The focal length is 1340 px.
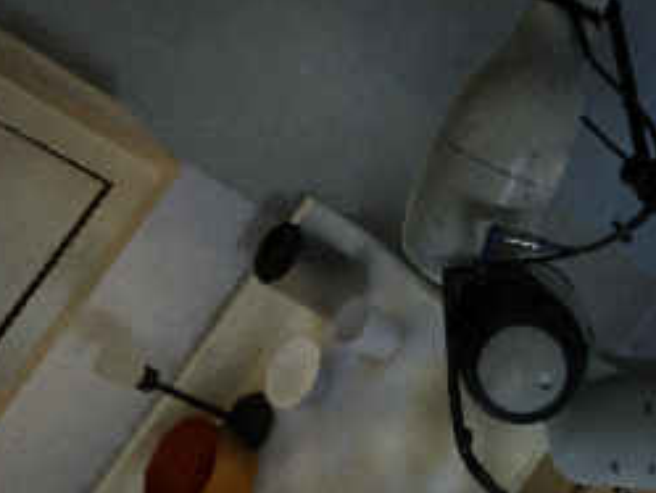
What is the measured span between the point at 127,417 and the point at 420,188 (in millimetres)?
1323

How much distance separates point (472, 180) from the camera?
105.4 cm

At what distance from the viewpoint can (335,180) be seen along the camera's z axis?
2301 millimetres

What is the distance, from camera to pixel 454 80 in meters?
2.325

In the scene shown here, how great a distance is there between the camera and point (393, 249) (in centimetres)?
241.8

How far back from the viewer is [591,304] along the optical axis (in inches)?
106.75

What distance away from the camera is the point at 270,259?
2211 millimetres

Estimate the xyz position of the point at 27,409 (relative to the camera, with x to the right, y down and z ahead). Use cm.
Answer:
(-46.0, 25.0, 221.9)

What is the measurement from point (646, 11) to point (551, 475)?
96.9 centimetres

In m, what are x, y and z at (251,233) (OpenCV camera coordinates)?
(-0.123, -0.023, 2.269)

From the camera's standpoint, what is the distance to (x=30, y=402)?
221.5cm

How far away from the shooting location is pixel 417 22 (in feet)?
7.353

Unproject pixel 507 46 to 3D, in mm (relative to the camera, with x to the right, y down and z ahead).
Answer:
(148, -166, 1104)

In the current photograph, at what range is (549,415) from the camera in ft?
3.404
